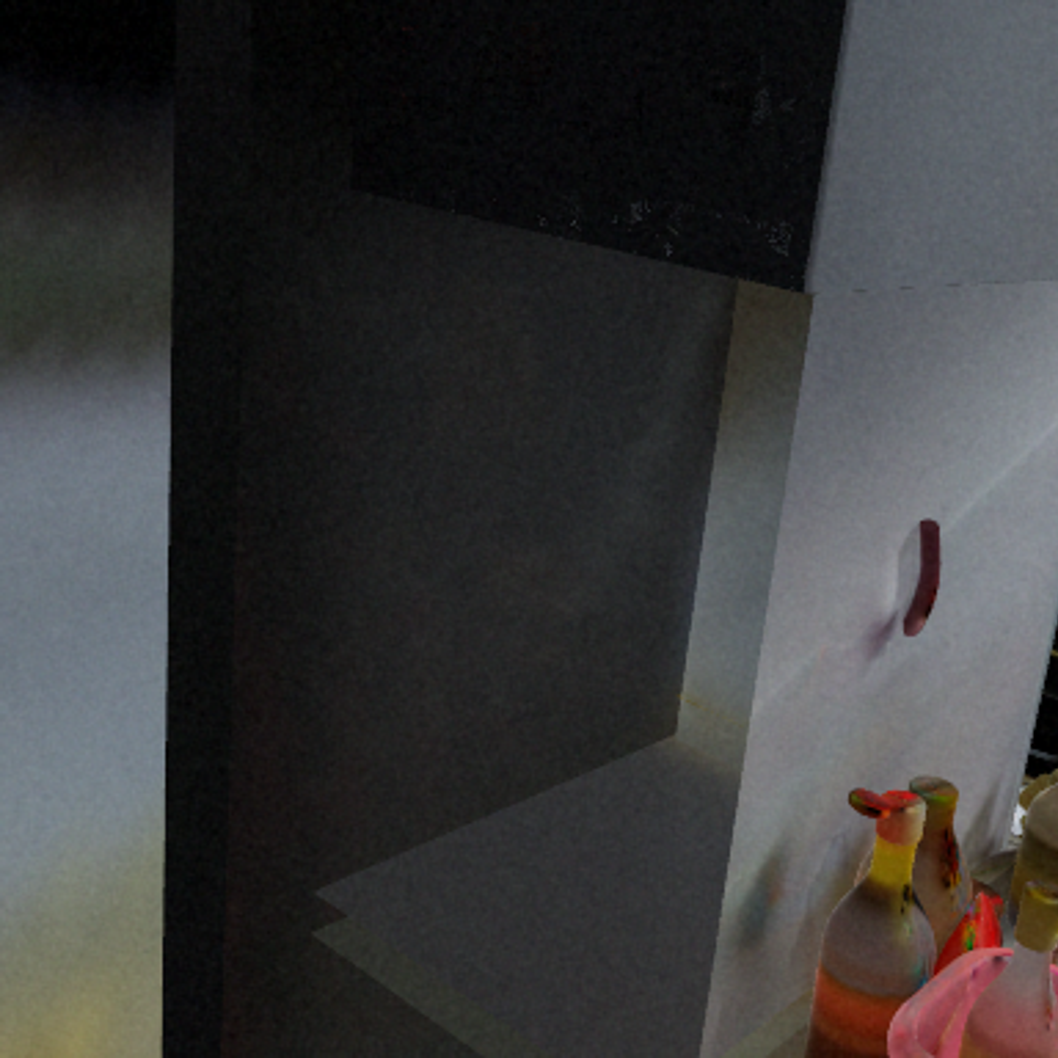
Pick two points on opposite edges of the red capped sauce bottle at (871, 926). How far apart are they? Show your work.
Physical size ~ 7.4 cm
Opposite edges: (829, 920), (933, 936)
Size in the image = sqrt((933 - 829)**2 + (936 - 920)**2) = 105 px
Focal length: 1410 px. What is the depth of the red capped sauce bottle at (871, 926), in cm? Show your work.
Distance from the camera = focal length * physical size / size in the image = 1410 * 7.4 / 105 = 99.4 cm
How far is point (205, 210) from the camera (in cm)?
104.5
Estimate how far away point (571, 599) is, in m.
1.44
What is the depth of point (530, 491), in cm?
134.1
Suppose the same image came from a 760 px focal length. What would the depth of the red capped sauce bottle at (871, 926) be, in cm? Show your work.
Distance from the camera = focal length * physical size / size in the image = 760 * 7.4 / 105 = 53.6 cm
